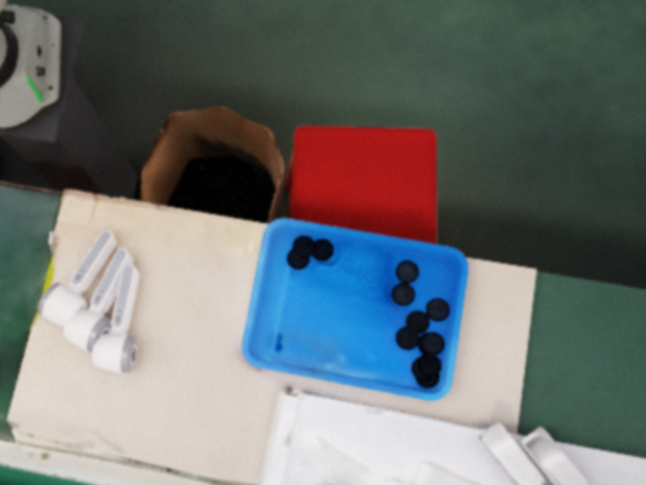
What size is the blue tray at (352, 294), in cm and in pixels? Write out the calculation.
Real span ≈ 32.7 cm
Edge pixels: (252, 289), (460, 327)
Span in pixels = √((460 − 252)² + (327 − 289)²) = 211 px
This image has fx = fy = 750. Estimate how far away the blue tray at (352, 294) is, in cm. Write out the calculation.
Depth = focal length × real span ÷ span in pixels = 750 × 32.7 ÷ 211 = 116.2 cm
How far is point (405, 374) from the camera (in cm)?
116.9
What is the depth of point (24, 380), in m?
1.205
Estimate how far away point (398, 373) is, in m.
1.170
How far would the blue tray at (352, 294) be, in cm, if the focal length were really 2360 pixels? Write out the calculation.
Depth = focal length × real span ÷ span in pixels = 2360 × 32.7 ÷ 211 = 365.7 cm
